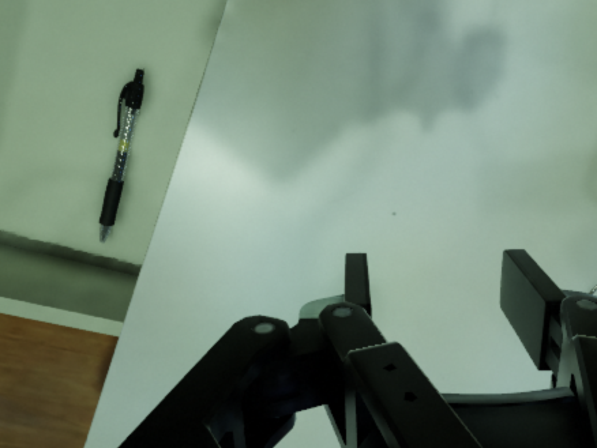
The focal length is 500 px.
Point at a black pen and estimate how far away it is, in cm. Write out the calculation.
Position in the image: (131, 116)
Endpoints: (105, 240), (137, 69)
Size in pixels = √((137 - 105)² + (240 - 69)²) = 174 px
Physical size ≈ 13.9 cm
Distance = focal length × physical size / size in pixels = 500 × 13.9 / 174 = 39.9 cm
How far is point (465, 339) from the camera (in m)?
0.35
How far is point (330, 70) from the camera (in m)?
0.27
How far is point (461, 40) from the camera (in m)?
0.28
